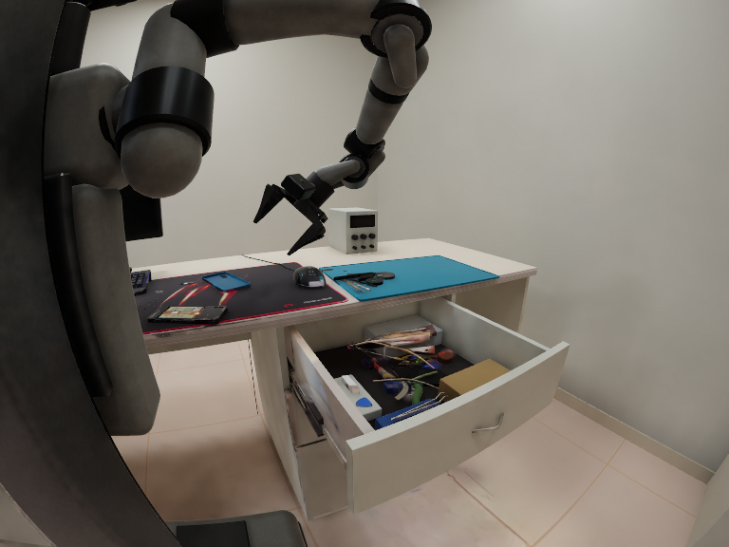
The blue mat at pixel [410, 275] and the white desk drawer at pixel [405, 463] differ in depth, and the closer of them is the white desk drawer.
From the viewpoint of this photo, the blue phone back cover at pixel [214, 281] is 80 cm away.
Of the bench power supply at pixel [350, 225] and the black phone at pixel [176, 317], the more remote from the camera is the bench power supply.
From the viewpoint of this photo, point [66, 151] is 19 cm away.
Of point [467, 75] and point [335, 238], nearest the camera position is point [335, 238].
Of the two, point [495, 25] and point [421, 185], the farther is point [421, 185].
